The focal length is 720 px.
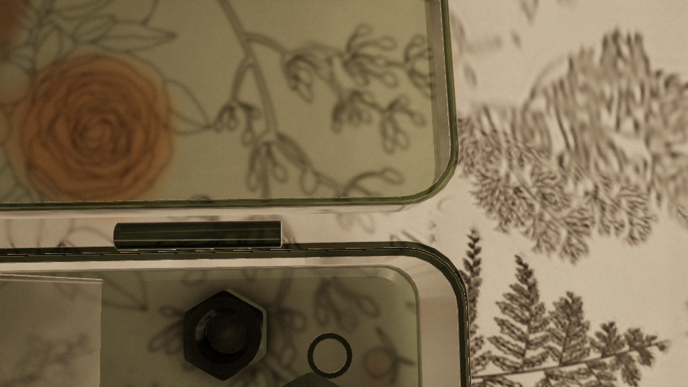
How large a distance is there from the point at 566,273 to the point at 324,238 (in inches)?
2.34

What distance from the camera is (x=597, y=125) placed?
0.18 metres

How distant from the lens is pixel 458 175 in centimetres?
17.7

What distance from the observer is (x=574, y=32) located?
0.597ft

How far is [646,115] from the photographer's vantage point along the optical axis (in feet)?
0.59

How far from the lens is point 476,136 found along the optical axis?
0.18m

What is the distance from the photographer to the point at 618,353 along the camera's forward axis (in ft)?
0.57

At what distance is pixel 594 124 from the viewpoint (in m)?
0.18

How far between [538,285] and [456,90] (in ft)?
0.17

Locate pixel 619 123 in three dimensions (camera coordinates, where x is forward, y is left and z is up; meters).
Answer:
(0.180, -0.069, 0.017)

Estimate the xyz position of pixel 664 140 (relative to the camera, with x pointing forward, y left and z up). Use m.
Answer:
(0.179, -0.079, 0.013)

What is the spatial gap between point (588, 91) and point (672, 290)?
0.173ft

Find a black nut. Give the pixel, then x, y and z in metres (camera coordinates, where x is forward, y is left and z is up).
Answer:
(193,325), at (0.159, 0.033, -0.029)

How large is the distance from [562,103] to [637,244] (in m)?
0.04

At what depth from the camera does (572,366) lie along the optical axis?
0.17m
